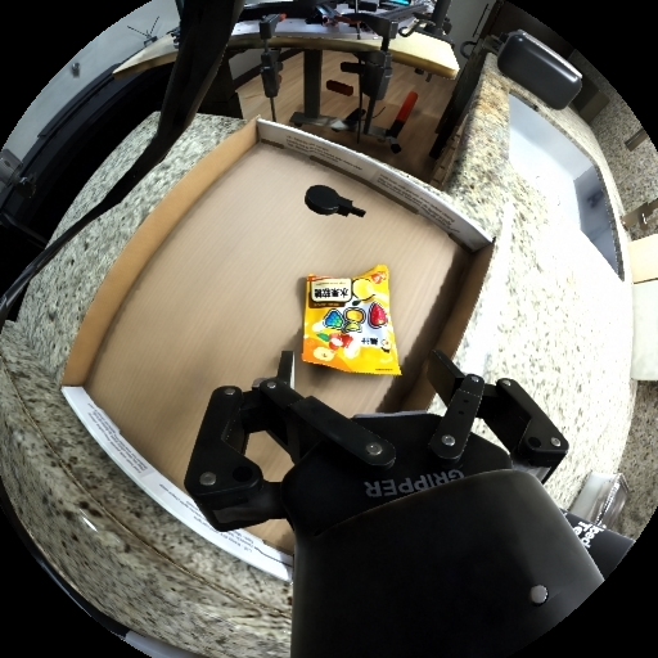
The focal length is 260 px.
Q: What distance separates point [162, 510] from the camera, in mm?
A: Point [162, 510] sits about 172 mm away.
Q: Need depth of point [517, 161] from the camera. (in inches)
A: It's 19.9 in away.
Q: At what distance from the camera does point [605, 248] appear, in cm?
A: 37.1 cm, roughly.
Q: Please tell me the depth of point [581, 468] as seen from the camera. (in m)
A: I'd estimate 0.224 m.
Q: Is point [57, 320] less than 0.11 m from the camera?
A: no
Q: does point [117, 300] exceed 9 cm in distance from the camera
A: yes
